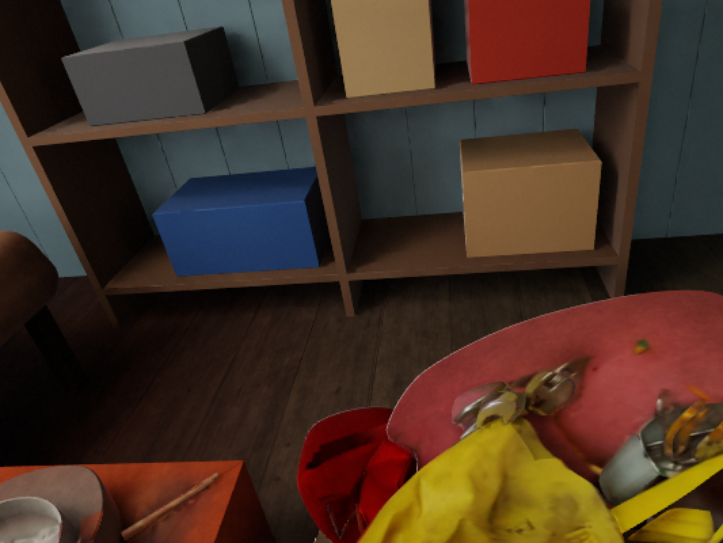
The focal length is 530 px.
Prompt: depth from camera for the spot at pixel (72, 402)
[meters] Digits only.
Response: 1.35

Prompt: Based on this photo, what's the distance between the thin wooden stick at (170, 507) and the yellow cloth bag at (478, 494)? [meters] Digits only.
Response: 0.43

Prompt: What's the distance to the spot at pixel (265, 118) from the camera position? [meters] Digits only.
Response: 1.21

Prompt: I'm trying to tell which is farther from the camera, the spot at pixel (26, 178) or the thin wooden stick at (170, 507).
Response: spot at pixel (26, 178)

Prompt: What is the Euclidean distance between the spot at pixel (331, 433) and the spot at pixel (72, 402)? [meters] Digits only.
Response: 0.82

